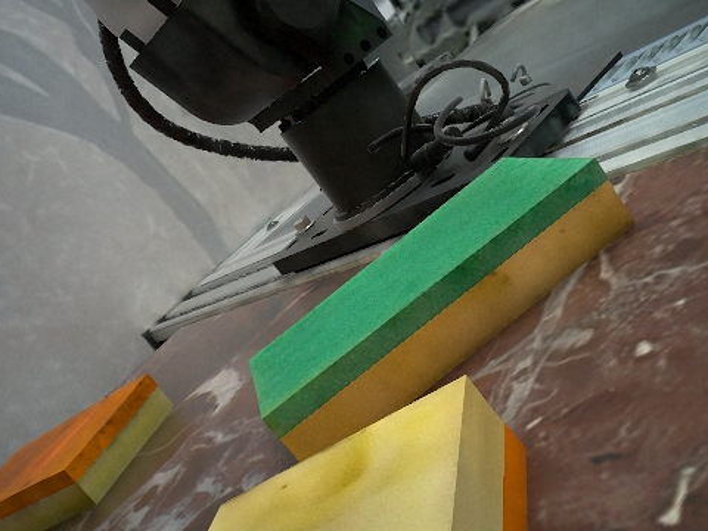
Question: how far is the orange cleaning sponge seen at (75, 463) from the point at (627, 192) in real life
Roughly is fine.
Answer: 10 inches

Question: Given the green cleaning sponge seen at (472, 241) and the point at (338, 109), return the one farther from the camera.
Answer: The point at (338, 109)

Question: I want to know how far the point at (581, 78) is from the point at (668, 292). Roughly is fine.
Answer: 9 inches

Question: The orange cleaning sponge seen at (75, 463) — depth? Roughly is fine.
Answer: 13 inches

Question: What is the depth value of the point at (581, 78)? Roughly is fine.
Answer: 16 inches

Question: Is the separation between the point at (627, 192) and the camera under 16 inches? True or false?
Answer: True

